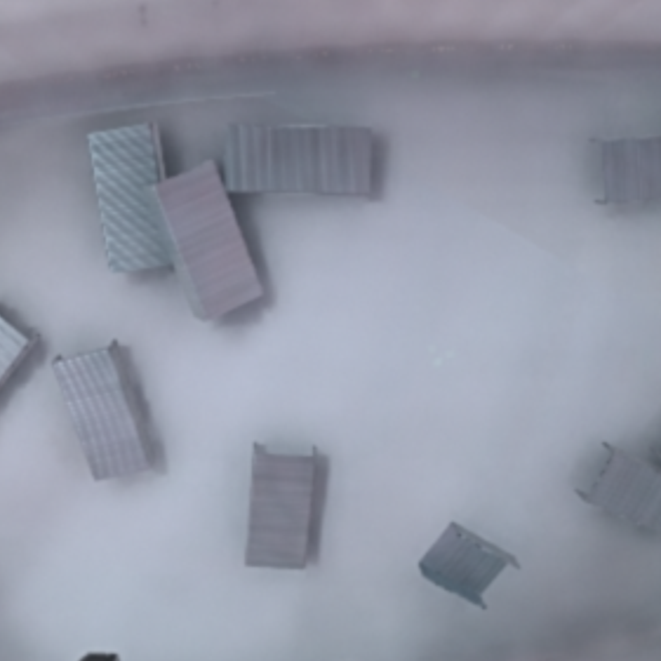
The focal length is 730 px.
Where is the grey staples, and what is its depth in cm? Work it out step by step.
Position in the image: (281, 525)
Edge pixels: (249, 503), (310, 508)
Span in the image = sqrt((310 - 249)^2 + (508 - 503)^2) = 61 px
Actual span: about 1.2 cm
Depth = focal length * actual span / span in the image = 730 * 1.2 / 61 = 14.4 cm
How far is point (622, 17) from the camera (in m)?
0.11
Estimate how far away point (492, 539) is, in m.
0.15
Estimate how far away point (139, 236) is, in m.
0.14
